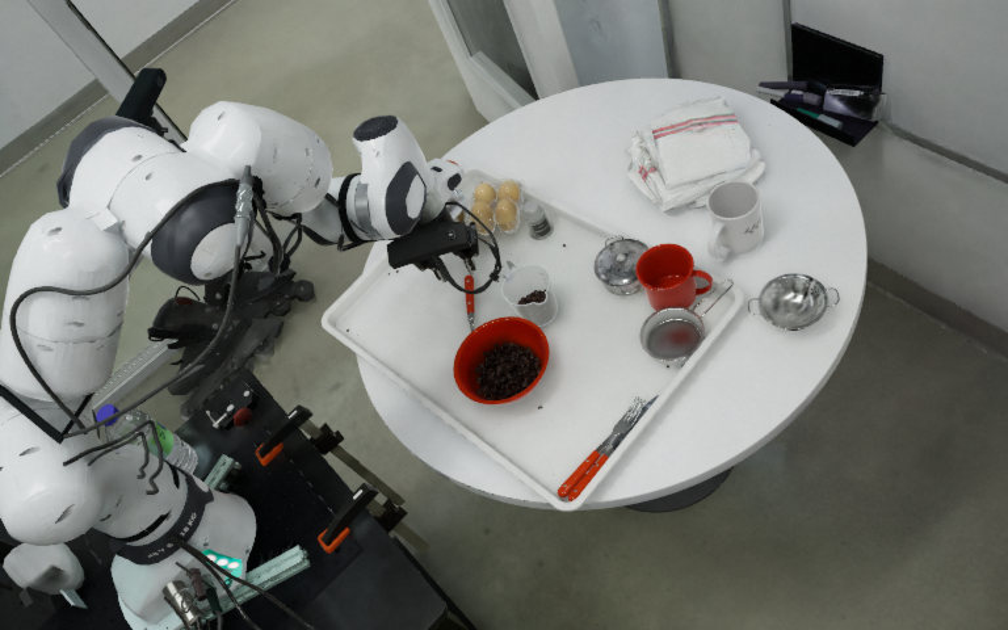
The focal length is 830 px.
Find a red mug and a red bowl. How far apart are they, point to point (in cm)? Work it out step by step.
Red mug: at (658, 264), depth ~ 134.9 cm
Red bowl: at (465, 381), depth ~ 134.8 cm
Gap in the image plane ~ 36.8 cm
Depth gap = 134.9 - 134.8 = 0.1 cm
Distance = sqrt(gap in the image plane**2 + depth gap**2) = sqrt(36.8**2 + 0.1**2) = 36.8 cm
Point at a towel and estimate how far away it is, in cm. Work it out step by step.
Location: (697, 147)
Edges: (654, 165), (738, 123)
Size in the image = sqrt((738 - 654)**2 + (165 - 123)**2) = 94 px
Actual size ~ 16.3 cm
Depth = focal length * actual size / size in the image = 830 * 16.3 / 94 = 143.9 cm
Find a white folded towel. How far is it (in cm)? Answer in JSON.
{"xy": [696, 193], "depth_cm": 141.6}
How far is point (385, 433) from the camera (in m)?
2.284
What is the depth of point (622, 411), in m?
1.269
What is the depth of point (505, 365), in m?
1.364
